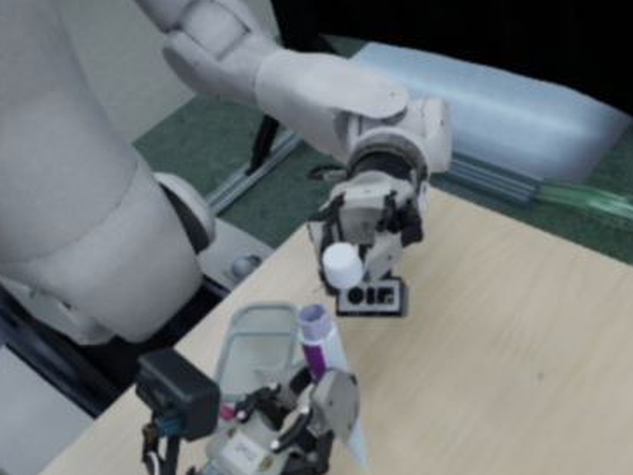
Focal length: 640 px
Input: Quick one: depth of the spot at pixel (523, 240)?
Output: 80.5 cm.
Input: Quick one: depth of the spot at pixel (454, 284)?
Output: 78.2 cm.
Input: Quick one: depth of the spot at pixel (173, 220)?
Output: 81.9 cm.
Input: Quick one: depth of the spot at pixel (255, 153)?
Output: 195.4 cm.
Input: Quick one: depth of the spot at pixel (456, 44)?
Output: 211.5 cm.
Input: Quick one: depth of the spot at pixel (211, 11)?
Output: 80.2 cm.
Input: What's the depth of the spot at pixel (452, 449) in this frame?
Output: 64.0 cm.
